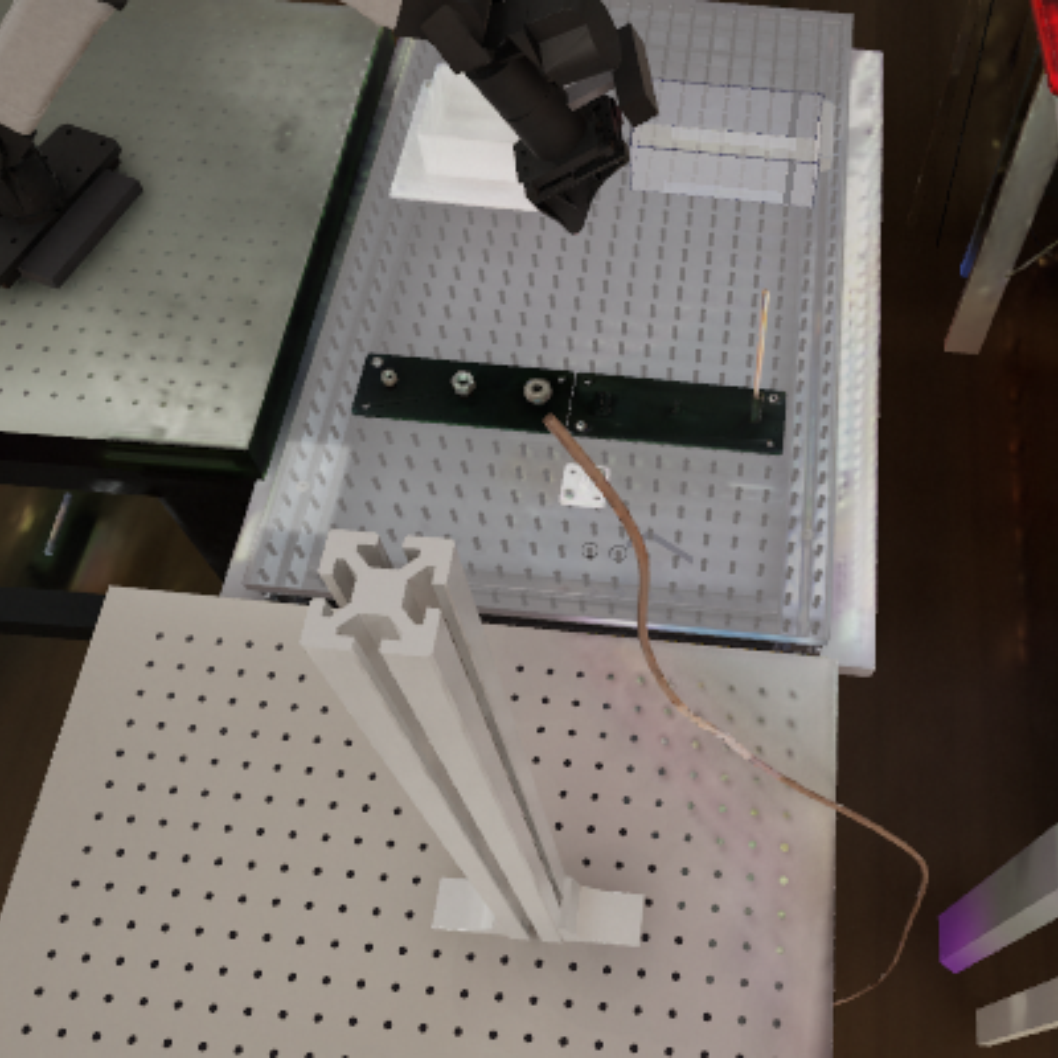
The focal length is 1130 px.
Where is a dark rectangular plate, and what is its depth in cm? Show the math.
Location: (599, 403)
Endpoints: (571, 403), (785, 423)
Span in the image = sqrt((785 - 571)^2 + (423 - 403)^2) = 215 px
Physical span ≈ 20.0 cm
Depth = focal length * physical span / span in the image = 1130 * 20.0 / 215 = 105.1 cm
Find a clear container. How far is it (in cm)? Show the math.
Location: (755, 165)
Endpoints: (629, 132), (832, 152)
Span in the image = sqrt((832 - 629)^2 + (152 - 132)^2) = 204 px
Physical span ≈ 21.6 cm
Depth = focal length * physical span / span in the image = 1130 * 21.6 / 204 = 119.6 cm
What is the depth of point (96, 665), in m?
0.922
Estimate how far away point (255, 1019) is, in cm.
79.9
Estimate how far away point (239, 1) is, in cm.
128.6
